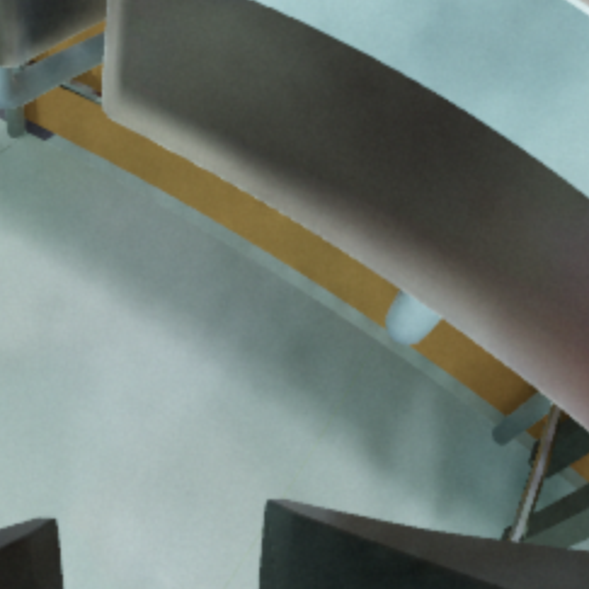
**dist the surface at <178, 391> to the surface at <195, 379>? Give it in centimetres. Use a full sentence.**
The distance separating the surface at <178, 391> and the surface at <195, 379> is roughly 3.5cm.

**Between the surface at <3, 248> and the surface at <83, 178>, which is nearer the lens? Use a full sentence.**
Between the surface at <3, 248> and the surface at <83, 178>, the nearer to the camera turns out to be the surface at <3, 248>.

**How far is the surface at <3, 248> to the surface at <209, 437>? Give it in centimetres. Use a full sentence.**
The straight-line distance between the surface at <3, 248> and the surface at <209, 437> is 48.4cm.

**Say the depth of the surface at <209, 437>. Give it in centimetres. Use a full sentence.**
In this image, the depth of the surface at <209, 437> is roughly 87.0cm.

